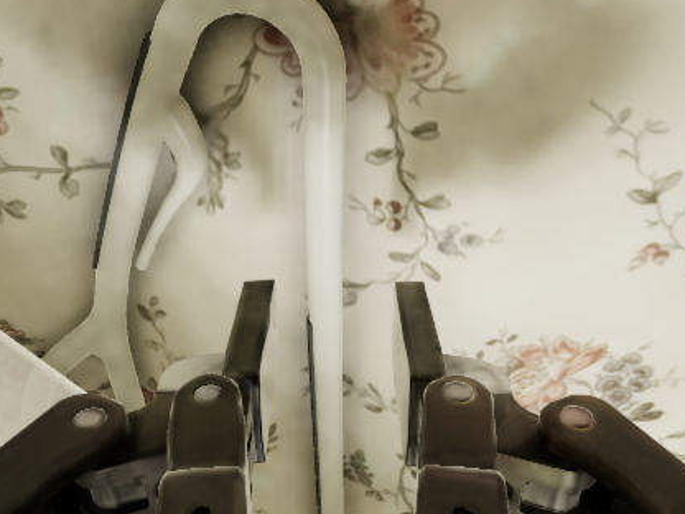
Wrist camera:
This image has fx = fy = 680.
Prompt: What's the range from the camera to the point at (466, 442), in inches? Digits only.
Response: 4.1

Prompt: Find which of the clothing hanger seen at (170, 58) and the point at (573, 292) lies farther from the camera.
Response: point at (573, 292)

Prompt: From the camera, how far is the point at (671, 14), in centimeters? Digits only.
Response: 13.6

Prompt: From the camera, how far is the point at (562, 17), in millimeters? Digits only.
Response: 140

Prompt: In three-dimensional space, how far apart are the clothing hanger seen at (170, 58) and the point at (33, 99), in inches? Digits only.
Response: 1.6

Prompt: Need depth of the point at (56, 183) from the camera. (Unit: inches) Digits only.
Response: 7.6

